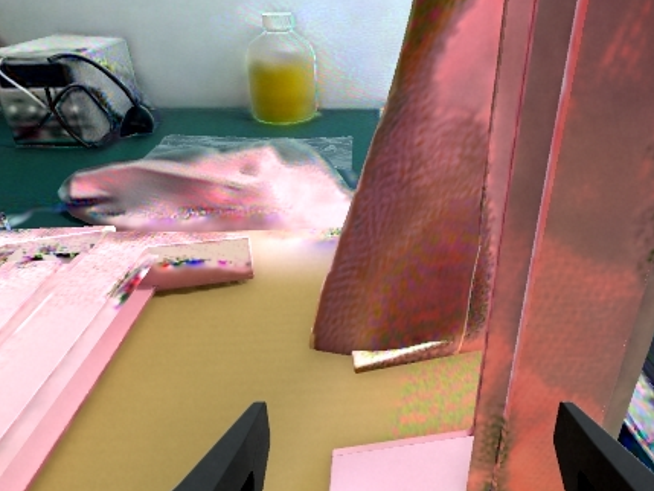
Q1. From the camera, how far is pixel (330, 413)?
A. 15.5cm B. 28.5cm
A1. B

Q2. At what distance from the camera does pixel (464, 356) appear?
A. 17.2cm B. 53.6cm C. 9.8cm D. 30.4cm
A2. D

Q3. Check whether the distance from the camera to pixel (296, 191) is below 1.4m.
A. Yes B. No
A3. A

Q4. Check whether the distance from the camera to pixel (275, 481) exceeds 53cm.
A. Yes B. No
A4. B

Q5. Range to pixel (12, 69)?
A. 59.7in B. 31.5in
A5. B

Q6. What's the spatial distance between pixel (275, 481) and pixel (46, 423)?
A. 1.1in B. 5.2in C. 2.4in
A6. B

